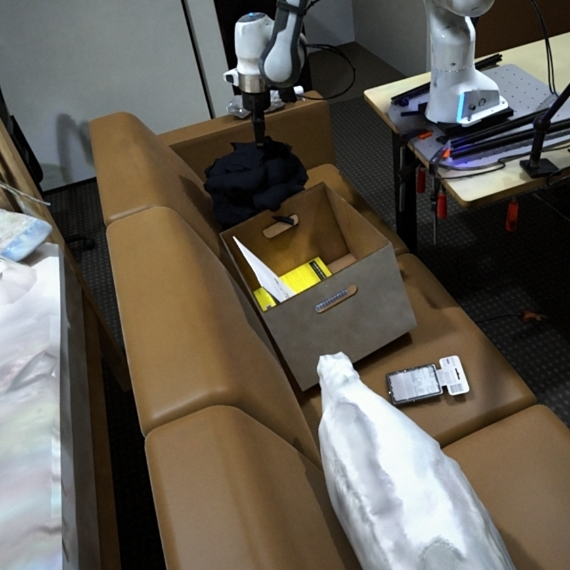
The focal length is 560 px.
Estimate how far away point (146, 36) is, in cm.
276.9
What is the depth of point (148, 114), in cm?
299.1
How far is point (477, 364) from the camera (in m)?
1.314
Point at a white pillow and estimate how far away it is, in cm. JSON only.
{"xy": [401, 501], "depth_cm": 74.3}
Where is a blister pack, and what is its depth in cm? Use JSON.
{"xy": [407, 380], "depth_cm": 128.5}
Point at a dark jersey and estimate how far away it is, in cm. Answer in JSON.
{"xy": [238, 178], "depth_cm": 148.5}
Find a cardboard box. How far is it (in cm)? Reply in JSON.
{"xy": [368, 264], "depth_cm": 120.1}
